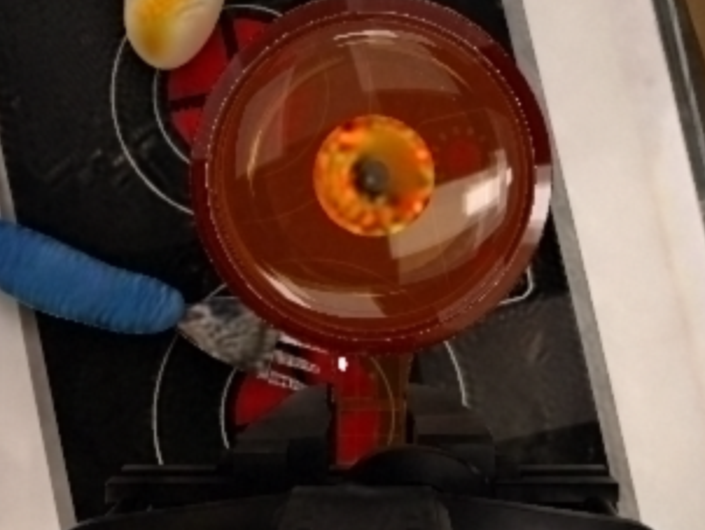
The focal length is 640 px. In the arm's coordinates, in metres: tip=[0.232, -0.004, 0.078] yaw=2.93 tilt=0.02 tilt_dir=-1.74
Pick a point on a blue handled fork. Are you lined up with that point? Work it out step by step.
Blue handled fork: at (110, 300)
Spot straight below the gripper: (374, 381)
Offset right in the image ≈ -0.085 m
Offset up in the image ≈ 0.030 m
Image right, in the arm's axes = (cos(yaw), sin(yaw)) = (cos(2.93), sin(2.93)) = (-0.978, 0.210)
Image up, in the arm's axes = (-sin(yaw), cos(yaw)) = (-0.210, -0.978)
Move = offset right × image right + offset up × image up = -0.085 × (-0.978, 0.210) + 0.030 × (-0.210, -0.978) = (0.077, -0.047) m
New position = tip + move = (0.232, -0.004) + (0.077, -0.047) = (0.309, -0.051) m
Distance to move = √(0.077² + (-0.047)²) = 0.090 m
Lined up (within 0.02 m)? 0.090 ≥ 0.02, so no
